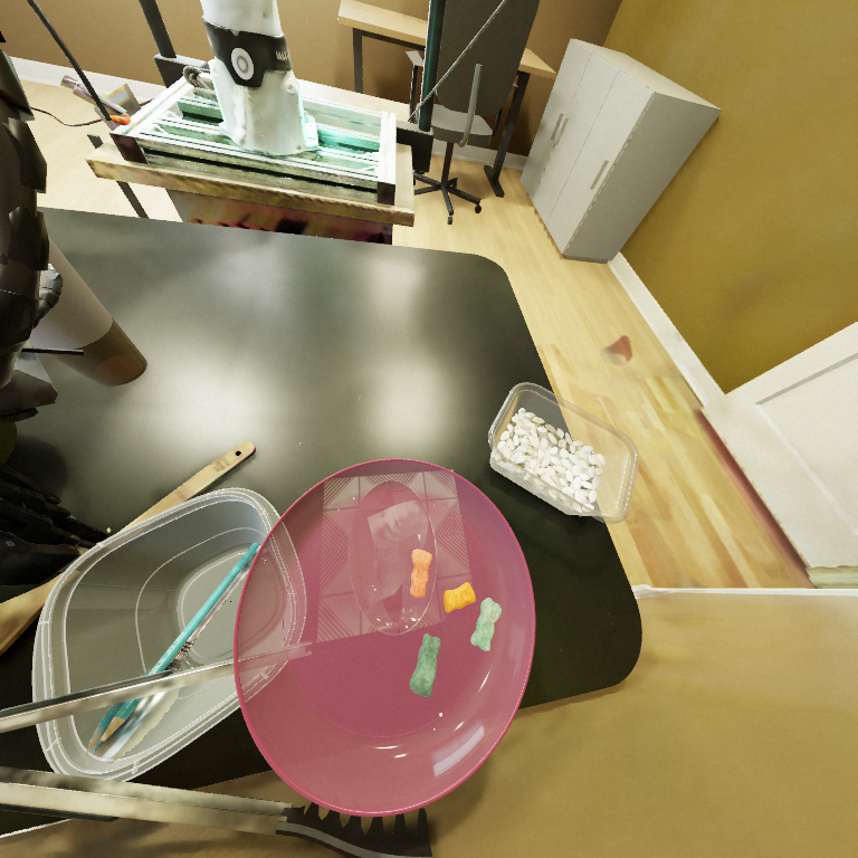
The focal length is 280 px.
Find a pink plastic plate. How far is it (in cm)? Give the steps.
Position in the image: (358, 713)
Edges: (233, 637), (535, 637)
Span in the image = 535 − 233 = 302 px
Actual span ≈ 18.7 cm
Depth = focal length × actual span ÷ span in the image = 280 × 18.7 ÷ 302 = 17.3 cm
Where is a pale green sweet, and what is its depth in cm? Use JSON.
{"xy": [487, 630], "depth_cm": 19.3}
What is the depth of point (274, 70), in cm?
48.1
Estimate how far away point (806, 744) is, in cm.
20.0
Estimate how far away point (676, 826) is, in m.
0.153
